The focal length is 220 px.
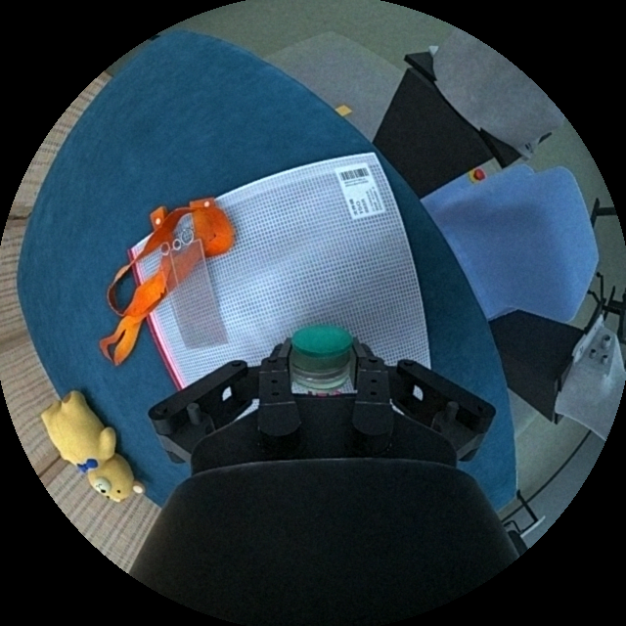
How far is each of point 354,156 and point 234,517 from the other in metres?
0.20

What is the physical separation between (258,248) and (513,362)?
0.51 metres

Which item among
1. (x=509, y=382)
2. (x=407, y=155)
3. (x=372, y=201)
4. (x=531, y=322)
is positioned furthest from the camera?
(x=509, y=382)

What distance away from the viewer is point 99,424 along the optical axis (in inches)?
8.01

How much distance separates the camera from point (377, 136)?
11.18 inches

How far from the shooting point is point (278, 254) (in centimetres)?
16.2

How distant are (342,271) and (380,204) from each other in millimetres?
61

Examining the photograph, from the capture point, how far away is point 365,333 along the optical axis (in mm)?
173

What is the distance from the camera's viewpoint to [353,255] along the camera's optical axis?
0.527 feet

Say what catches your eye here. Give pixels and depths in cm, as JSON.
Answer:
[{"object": "yellow plush toy", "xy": [117, 469], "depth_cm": 19.6}, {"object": "orange neck ribbon", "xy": [143, 305], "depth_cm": 16.6}, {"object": "clear card holder", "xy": [196, 285], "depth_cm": 16.0}, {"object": "colourful feather shuttlecock", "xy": [327, 345], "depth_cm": 12.3}]

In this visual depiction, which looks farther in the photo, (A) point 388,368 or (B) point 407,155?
(B) point 407,155

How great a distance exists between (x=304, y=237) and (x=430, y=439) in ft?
0.49

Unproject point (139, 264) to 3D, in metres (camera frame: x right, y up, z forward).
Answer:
(-0.168, 0.047, 0.164)

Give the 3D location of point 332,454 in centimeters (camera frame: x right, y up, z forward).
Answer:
(0.5, -4.0, 5.3)

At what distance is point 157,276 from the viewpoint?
0.525 ft

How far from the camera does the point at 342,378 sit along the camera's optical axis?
0.13 metres

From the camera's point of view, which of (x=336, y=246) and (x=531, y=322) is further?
(x=531, y=322)

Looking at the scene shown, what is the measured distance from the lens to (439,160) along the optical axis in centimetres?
21.4
